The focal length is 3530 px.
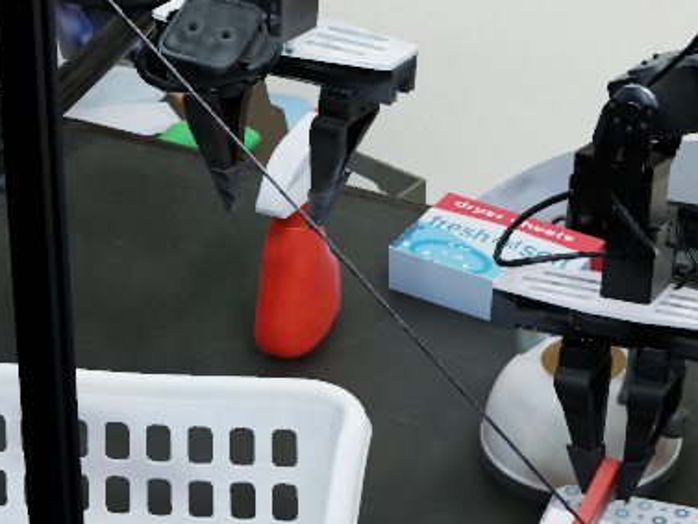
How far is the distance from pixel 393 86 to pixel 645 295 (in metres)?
0.18

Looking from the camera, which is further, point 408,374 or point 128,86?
point 128,86

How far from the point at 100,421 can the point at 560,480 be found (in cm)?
28.3

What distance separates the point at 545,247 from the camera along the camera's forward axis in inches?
92.15

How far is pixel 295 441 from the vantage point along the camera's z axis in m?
2.22

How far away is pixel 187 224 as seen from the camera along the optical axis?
2.43 m

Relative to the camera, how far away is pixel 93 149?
251.4 cm

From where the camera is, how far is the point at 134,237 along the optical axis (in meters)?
2.42

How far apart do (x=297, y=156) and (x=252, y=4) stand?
0.32 m

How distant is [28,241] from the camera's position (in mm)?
1592

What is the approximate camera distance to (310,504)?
2099 millimetres

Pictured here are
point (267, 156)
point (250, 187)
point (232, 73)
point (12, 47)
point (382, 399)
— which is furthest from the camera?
point (267, 156)

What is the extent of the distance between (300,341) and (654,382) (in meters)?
0.41

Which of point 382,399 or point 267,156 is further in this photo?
point 267,156

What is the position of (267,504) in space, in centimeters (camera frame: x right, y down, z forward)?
(-4.8, 14.4, 210.3)

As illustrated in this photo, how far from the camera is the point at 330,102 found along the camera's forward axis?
197.7 centimetres

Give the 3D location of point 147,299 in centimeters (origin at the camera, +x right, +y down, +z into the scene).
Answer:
(-13.4, 2.5, 235.3)
